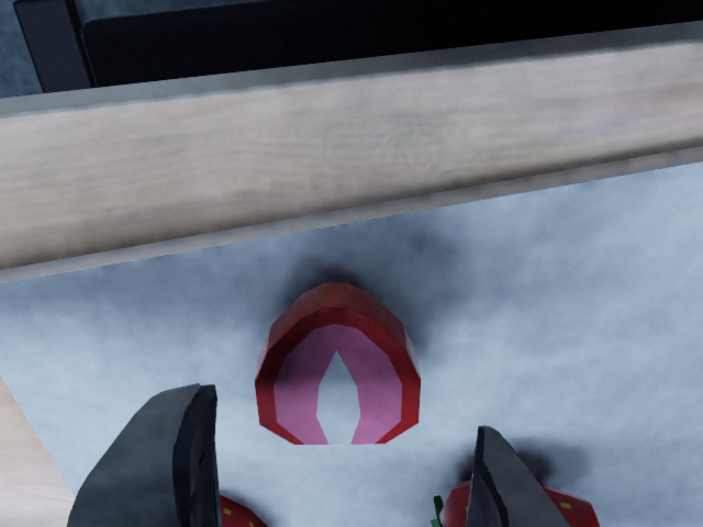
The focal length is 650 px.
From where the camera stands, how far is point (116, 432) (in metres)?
0.191

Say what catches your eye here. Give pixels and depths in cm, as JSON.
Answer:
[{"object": "strawberry", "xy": [312, 357], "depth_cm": 15.2}]

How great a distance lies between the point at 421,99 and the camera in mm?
149

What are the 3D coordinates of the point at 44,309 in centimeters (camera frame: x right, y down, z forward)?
(-8.0, 1.2, 16.8)

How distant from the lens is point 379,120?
0.151m

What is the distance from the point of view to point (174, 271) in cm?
16.2

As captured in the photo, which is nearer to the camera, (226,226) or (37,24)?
(226,226)

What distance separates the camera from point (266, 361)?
0.153 meters

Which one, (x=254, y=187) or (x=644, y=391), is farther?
(x=644, y=391)

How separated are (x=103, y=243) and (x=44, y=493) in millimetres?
104

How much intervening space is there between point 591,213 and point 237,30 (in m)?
0.117

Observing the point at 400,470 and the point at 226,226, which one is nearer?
the point at 226,226

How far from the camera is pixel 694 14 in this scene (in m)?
0.197

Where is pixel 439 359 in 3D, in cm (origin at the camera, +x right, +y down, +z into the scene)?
(2.4, 2.6, 17.7)

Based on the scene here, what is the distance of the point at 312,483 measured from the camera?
0.666 ft

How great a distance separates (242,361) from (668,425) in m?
0.124

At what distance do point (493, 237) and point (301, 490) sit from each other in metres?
0.103

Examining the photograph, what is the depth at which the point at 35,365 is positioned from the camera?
17.7cm
